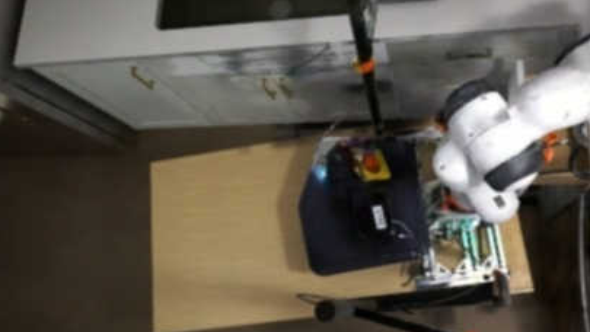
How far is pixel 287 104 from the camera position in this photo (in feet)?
7.380

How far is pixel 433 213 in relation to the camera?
149.3 cm

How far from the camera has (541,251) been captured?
2.161m

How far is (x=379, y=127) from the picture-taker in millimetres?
1639

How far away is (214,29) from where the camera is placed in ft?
5.854

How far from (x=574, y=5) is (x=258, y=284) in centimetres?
130.5

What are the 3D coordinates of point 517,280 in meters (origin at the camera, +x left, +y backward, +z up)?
(-0.674, -1.503, -0.346)

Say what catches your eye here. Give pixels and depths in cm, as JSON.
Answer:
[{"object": "small black box", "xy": [366, 204], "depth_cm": 141.2}, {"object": "sink door", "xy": [268, 104], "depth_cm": 226.9}, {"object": "emergency stop box", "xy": [366, 160], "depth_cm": 141.1}]

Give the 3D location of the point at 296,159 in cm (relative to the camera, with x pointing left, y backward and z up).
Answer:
(-0.6, -176.3, 2.2)

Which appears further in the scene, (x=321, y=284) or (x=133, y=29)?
(x=133, y=29)

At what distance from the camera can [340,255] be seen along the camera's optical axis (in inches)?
56.95

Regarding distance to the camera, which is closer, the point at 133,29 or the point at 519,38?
the point at 519,38

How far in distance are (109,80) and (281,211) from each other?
957mm

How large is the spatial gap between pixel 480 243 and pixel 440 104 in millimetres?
792

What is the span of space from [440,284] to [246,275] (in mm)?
626

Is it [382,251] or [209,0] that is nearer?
[382,251]

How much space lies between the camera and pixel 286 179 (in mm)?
1753

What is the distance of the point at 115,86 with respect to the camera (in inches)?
86.07
